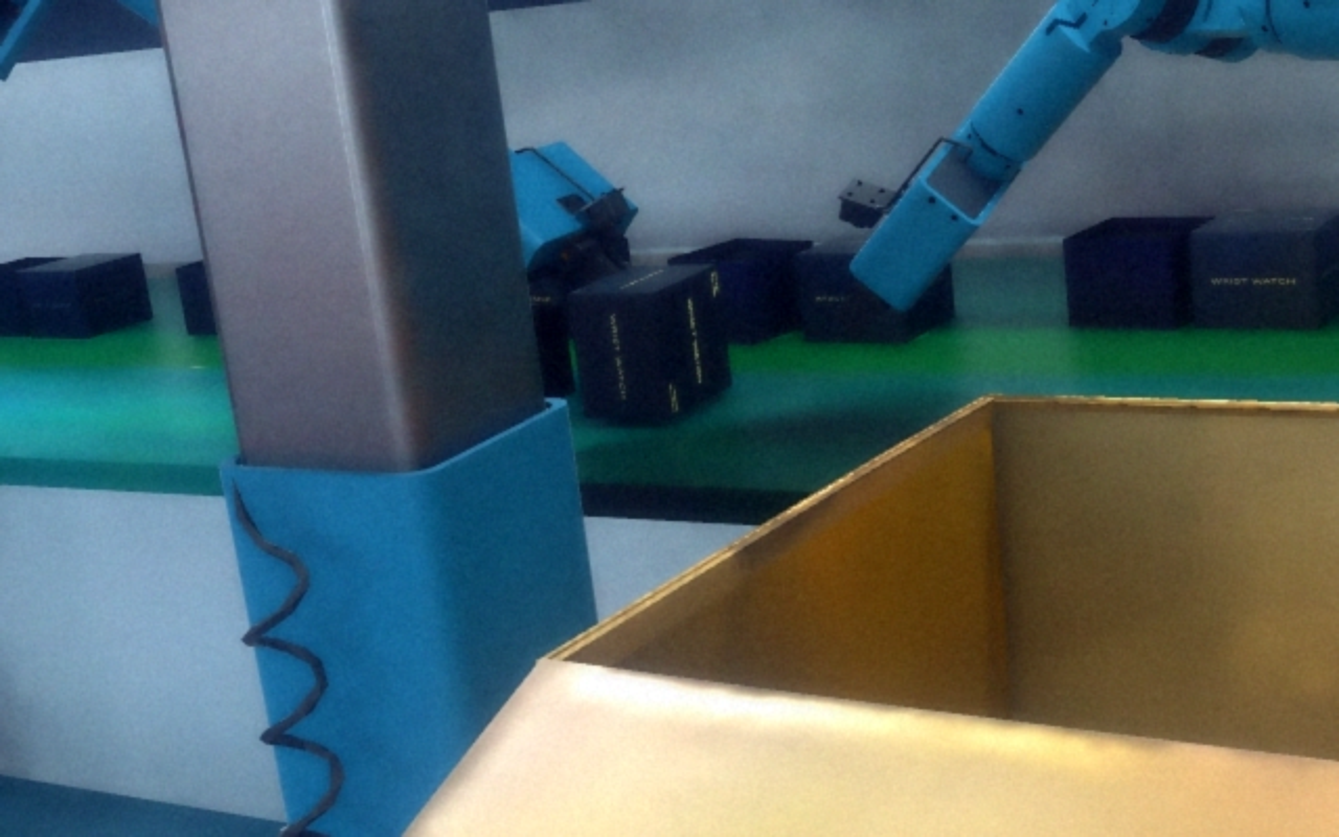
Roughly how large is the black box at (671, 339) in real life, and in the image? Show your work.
Physical span ≈ 11.5 cm
Edges: (575, 352), (725, 333)
Span in pixels = √((725 - 575)² + (352 - 333)²) = 151 px
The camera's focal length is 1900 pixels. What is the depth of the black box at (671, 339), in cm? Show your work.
Depth = focal length · physical span / span in pixels = 1900 · 11.5 / 151 = 144.7 cm
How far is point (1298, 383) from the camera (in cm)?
124.4
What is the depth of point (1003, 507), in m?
1.030
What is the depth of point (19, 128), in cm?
242.9
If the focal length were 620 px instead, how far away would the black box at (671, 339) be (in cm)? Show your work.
Depth = focal length · physical span / span in pixels = 620 · 11.5 / 151 = 47.2 cm
